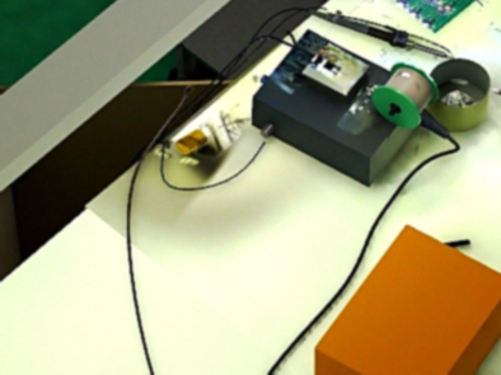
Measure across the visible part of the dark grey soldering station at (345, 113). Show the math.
True size ~ 20.8 cm
Edges: (270, 75), (403, 143)
Apparent size = sqrt((403 - 270)**2 + (143 - 75)**2) = 149 px
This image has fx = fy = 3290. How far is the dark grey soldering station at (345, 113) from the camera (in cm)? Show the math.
Distance = focal length * true size / apparent size = 3290 * 20.8 / 149 = 459.3 cm
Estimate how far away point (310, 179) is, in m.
4.568
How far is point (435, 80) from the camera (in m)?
4.645
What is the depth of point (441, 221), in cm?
453.4
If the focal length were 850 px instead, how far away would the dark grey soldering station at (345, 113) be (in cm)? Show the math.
Distance = focal length * true size / apparent size = 850 * 20.8 / 149 = 118.7 cm
